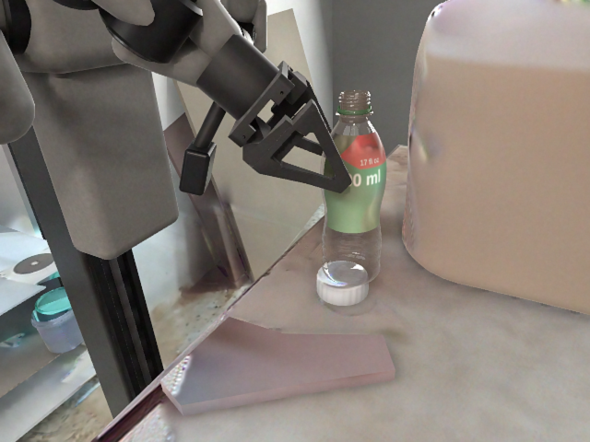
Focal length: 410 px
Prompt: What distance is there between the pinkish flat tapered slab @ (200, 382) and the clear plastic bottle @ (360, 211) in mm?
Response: 201 millimetres

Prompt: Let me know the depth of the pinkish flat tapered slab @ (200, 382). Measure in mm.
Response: 334 millimetres

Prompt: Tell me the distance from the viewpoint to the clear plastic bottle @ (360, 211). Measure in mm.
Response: 380 millimetres

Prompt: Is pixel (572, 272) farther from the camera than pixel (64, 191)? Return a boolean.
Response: false

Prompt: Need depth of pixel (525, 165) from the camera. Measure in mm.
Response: 363 millimetres

